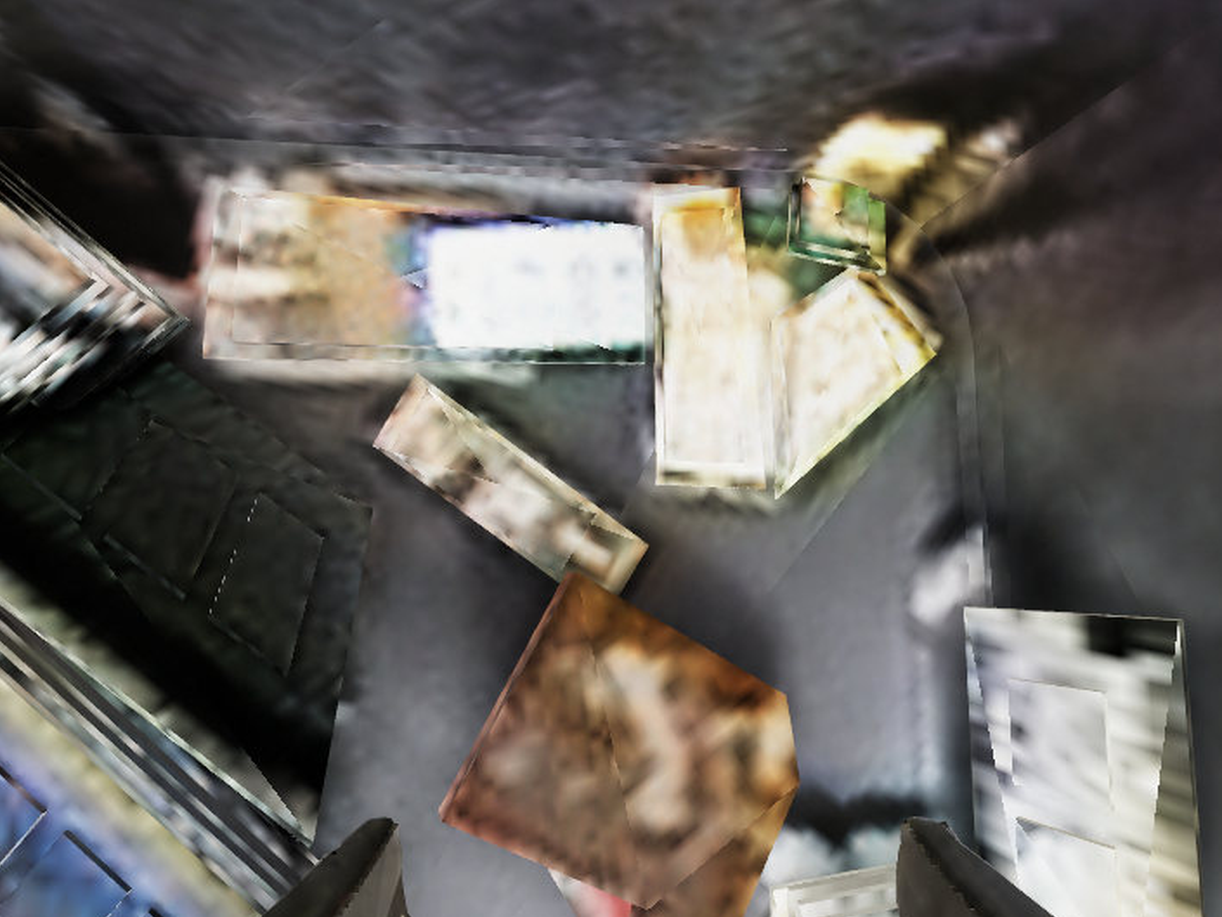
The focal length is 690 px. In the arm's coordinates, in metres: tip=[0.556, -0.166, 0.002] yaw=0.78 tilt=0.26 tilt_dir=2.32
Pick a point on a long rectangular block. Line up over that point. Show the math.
Long rectangular block: pixel (300, 252)
Spot straight below the gripper: (646, 810)
Gap right in the picture ~ -0.053 m
Gap up in the picture ~ 0.082 m
Picture right, in the arm's axes = (cos(yaw), sin(yaw)) = (cos(0.78), sin(0.78)) = (0.711, 0.703)
Picture up, in the arm's axes = (-sin(yaw), cos(yaw)) = (-0.703, 0.711)
Move = gap right * picture right + gap up * picture up = -0.053 * (0.711, 0.703) + 0.082 * (-0.703, 0.711) = (-0.095, 0.021) m
Target = tip + move = (0.556, -0.166) + (-0.095, 0.021) = (0.461, -0.145) m
Length of the move = sqrt((-0.095)**2 + 0.021**2) = 0.097 m
Lined up already (within 0.02 m)? 0.097 >= 0.02, so no
